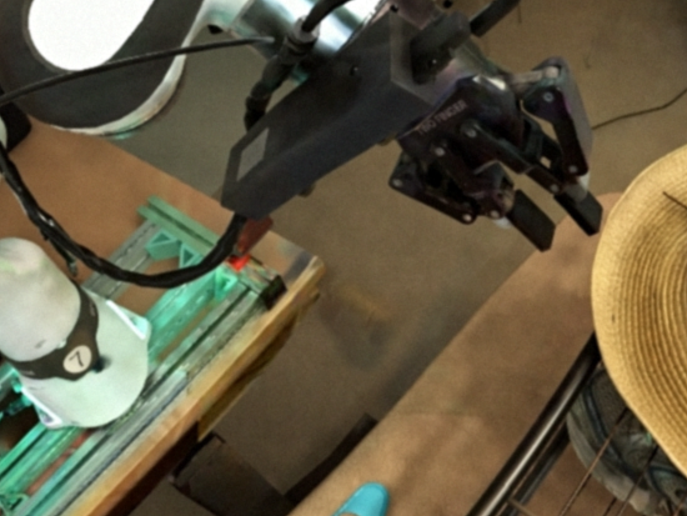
camera to the blue clothes hanger @ (374, 497) distance pls
Reply in plain English.
=> Relative to the camera, the blue clothes hanger @ (374, 497) sits at a depth of 645 millimetres.
Camera-to-pixel (174, 8) range? Reply in plain English.
=> The range from the camera to pixel (174, 8) is 247 millimetres.
Work out how far pixel (290, 427) is from the camera's viewpoint. Reply in plain English.
=> From the viewpoint of this photo, pixel (290, 427) is 1526 millimetres away.
How far is pixel (26, 337) from the blue clothes hanger @ (374, 497)? Reply in plain English.
=> Pixel (26, 337) and the blue clothes hanger @ (374, 497) sit about 393 millimetres from each other.
Is pixel (415, 490) less than 900 millimetres from the camera?
=> Yes.
how far is it pixel (209, 145) to pixel (174, 8)
Reply in plain English.
=> Measured in 3D, the distance from pixel (209, 145) to pixel (174, 8) is 2022 millimetres.
Is the camera closer to pixel (211, 469) than to pixel (26, 337)?
=> No.
